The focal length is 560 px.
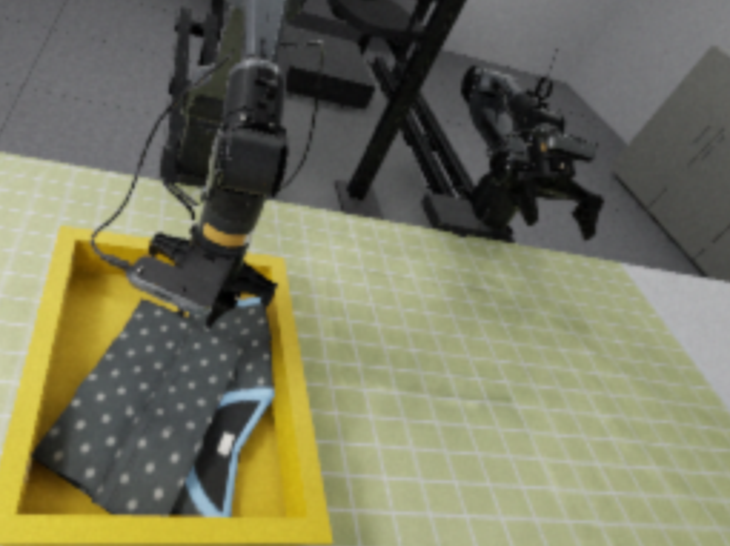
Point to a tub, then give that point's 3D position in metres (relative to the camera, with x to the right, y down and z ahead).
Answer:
(67, 341), at (-0.352, 0.081, 0.613)

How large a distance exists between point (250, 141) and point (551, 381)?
65.4 centimetres

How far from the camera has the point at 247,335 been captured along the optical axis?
717 millimetres

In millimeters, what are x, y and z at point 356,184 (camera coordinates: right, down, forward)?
(-26, -174, 1086)

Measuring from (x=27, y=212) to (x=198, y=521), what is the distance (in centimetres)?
50.1

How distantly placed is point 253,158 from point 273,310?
0.972ft

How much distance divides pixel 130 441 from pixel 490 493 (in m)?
0.44

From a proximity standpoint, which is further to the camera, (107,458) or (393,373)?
(393,373)

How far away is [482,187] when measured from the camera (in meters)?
1.17

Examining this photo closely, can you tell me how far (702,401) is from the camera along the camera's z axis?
3.470ft

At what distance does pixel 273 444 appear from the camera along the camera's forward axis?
648 mm

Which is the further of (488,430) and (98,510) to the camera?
(488,430)

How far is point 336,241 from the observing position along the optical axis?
3.144 ft

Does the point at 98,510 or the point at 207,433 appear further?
the point at 207,433

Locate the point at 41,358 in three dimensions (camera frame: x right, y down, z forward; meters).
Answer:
(-0.331, 0.088, 0.529)

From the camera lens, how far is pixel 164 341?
66.2cm

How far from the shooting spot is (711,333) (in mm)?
1234

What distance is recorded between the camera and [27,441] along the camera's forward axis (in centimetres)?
47.3
